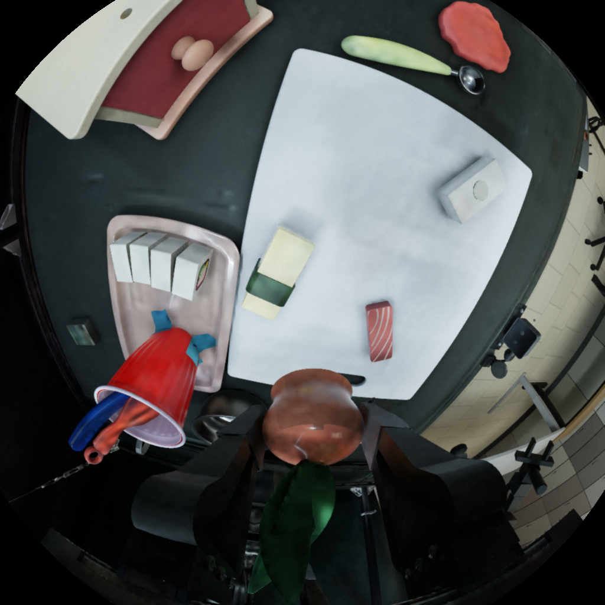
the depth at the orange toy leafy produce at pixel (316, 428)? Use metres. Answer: 0.081 metres
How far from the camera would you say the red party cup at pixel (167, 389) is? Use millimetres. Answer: 186 millimetres
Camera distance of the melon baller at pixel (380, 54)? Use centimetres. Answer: 11.4 centimetres
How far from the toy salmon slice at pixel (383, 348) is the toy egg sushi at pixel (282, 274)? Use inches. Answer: 5.8 inches
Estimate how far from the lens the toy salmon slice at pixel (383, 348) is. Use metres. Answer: 0.261 metres
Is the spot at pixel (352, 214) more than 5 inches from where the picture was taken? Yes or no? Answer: yes
